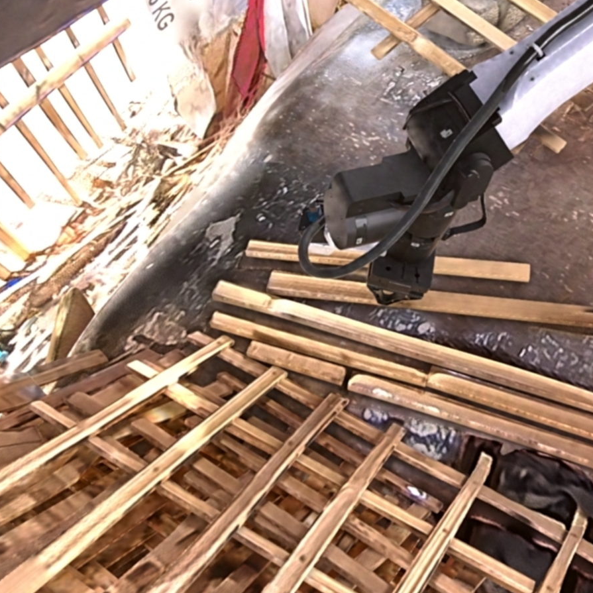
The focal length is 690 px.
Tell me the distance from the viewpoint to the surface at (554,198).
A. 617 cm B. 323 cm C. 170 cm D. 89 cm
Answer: D
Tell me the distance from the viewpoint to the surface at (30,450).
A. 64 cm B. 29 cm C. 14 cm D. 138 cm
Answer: A
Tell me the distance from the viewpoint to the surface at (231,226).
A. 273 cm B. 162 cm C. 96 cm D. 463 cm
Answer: C
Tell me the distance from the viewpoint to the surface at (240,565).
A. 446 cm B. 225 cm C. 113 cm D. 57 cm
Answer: D
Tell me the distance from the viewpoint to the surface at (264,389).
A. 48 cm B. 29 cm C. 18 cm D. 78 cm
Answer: D
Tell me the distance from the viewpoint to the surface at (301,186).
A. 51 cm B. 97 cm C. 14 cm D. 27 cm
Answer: B
